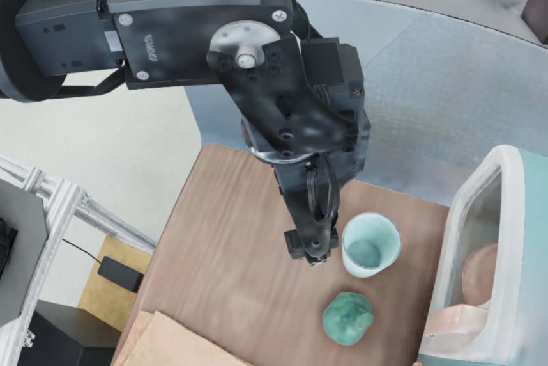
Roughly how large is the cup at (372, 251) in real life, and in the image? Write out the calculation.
Physical span ≈ 5.5 cm
Edges: (372, 211), (372, 274)
Span in pixels = 274 - 211 = 63 px
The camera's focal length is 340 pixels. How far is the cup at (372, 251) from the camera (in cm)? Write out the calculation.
Distance = focal length · physical span / span in pixels = 340 · 5.5 / 63 = 29.7 cm
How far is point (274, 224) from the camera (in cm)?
35.8
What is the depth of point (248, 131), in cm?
13.3
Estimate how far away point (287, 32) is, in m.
0.082
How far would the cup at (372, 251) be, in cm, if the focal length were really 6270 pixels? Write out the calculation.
Distance = focal length · physical span / span in pixels = 6270 · 5.5 / 63 = 547.4 cm
